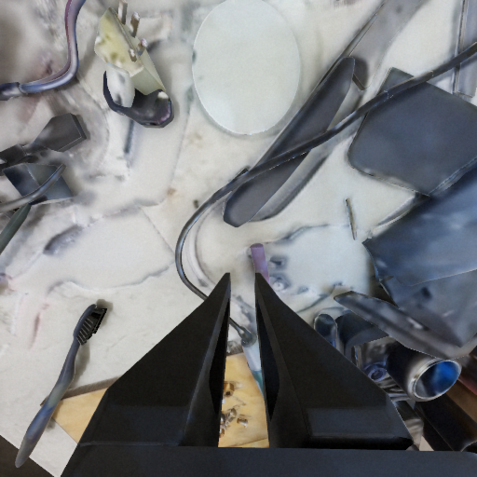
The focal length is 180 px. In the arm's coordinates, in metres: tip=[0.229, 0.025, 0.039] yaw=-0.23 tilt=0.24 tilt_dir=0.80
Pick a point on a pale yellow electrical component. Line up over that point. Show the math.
Pale yellow electrical component: pixel (128, 61)
Going straight down, the gripper lands at: (237, 259)
Gap right in the image ≈ -0.050 m
Gap up in the image ≈ 0.109 m
Image right, in the arm's axes = (cos(yaw), sin(yaw)) = (cos(-0.23), sin(-0.23)) = (0.974, -0.228)
Image up, in the arm's axes = (-sin(yaw), cos(yaw)) = (0.228, 0.974)
Move = gap right × image right + gap up × image up = -0.050 × (0.974, -0.228) + 0.109 × (0.228, 0.974) = (-0.024, 0.118) m
Target = tip + move = (0.229, 0.025) + (-0.024, 0.118) = (0.205, 0.143) m
Distance to move = √((-0.024)² + 0.118²) = 0.120 m
Already lined up (within 0.02 m)? 0.120 ≥ 0.02, so no
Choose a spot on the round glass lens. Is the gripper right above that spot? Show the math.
Round glass lens: pixel (246, 79)
Going straight down, the gripper lands at: (237, 259)
Gap right in the image ≈ 0.005 m
Gap up in the image ≈ 0.112 m
Image right, in the arm's axes = (cos(yaw), sin(yaw)) = (cos(-0.23), sin(-0.23)) = (0.974, -0.228)
Image up, in the arm's axes = (-sin(yaw), cos(yaw)) = (0.228, 0.974)
Move = gap right × image right + gap up × image up = 0.005 × (0.974, -0.228) + 0.112 × (0.228, 0.974) = (0.030, 0.108) m
Target = tip + move = (0.229, 0.025) + (0.030, 0.108) = (0.259, 0.133) m
Distance to move = √(0.030² + 0.108²) = 0.112 m
Lined up (within 0.02 m)? 0.112 ≥ 0.02, so no
